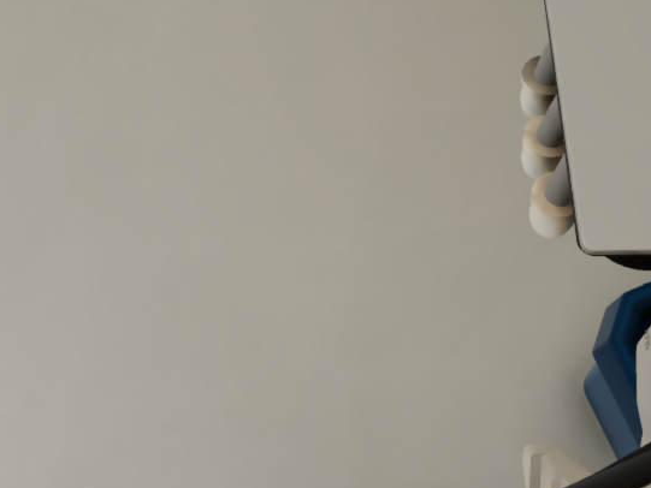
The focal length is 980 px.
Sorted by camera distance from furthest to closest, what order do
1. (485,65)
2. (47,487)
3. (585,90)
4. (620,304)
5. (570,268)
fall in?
(485,65) > (570,268) > (47,487) > (620,304) > (585,90)

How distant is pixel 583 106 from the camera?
3.35 inches

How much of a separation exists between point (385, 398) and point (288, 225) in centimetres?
5.6

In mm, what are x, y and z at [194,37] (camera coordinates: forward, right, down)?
(296, -40, -62)

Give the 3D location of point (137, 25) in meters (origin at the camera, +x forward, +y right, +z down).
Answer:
(0.297, -0.057, -0.066)

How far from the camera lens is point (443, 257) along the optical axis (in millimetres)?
277

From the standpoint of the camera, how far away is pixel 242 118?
288mm

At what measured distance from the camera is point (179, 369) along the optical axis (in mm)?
263

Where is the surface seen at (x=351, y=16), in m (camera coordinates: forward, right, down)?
(0.302, 0.008, -0.071)

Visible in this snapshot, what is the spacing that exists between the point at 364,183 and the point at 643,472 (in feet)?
0.695

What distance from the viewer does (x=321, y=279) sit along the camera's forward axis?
10.75 inches

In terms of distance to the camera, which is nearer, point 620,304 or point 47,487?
point 620,304

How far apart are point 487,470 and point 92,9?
178 mm

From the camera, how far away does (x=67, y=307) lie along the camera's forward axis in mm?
267

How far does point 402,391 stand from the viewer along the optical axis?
0.866 ft

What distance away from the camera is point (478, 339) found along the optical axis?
0.270 metres

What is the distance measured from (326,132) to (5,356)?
108mm

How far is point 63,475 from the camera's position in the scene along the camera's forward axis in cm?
25.3

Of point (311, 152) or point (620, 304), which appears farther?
point (311, 152)

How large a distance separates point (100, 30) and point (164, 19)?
0.063ft

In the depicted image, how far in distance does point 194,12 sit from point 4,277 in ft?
0.319

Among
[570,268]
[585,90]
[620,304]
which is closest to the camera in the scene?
[585,90]
